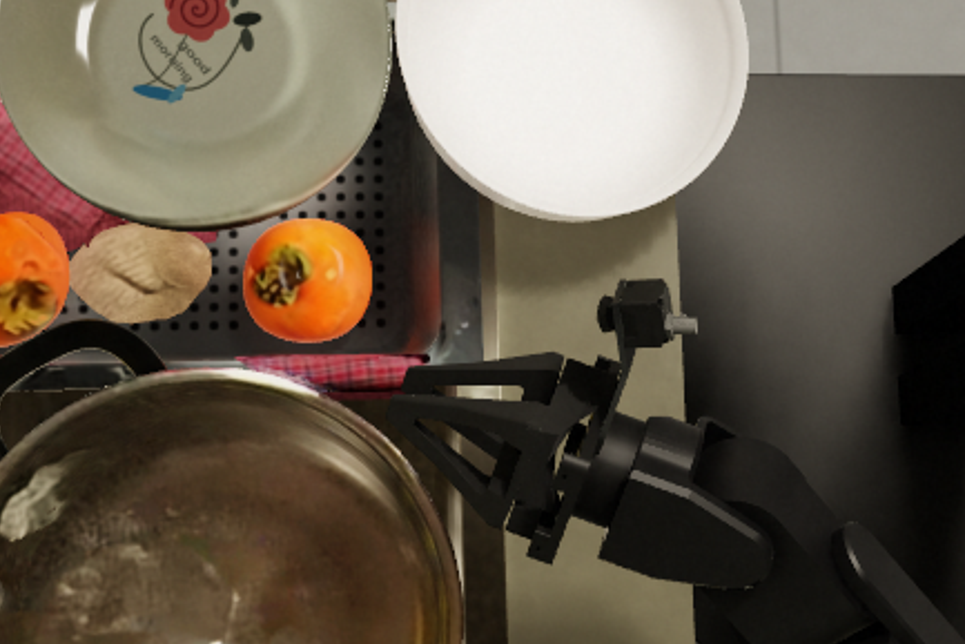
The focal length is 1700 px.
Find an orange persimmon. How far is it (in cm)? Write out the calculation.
Pixel: (12, 299)
Endpoints: (3, 213), (3, 347)
Size in pixels = 347 - 213 = 134 px
Actual size ≈ 8.3 cm
Distance = focal length * actual size / size in pixels = 1700 * 8.3 / 134 = 105.3 cm
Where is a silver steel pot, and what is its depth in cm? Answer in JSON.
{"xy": [179, 553], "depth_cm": 111.8}
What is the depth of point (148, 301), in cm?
108.1
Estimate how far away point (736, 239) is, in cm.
175.4
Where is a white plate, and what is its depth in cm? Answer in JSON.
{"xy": [134, 92], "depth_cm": 86.8}
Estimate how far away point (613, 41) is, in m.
1.080
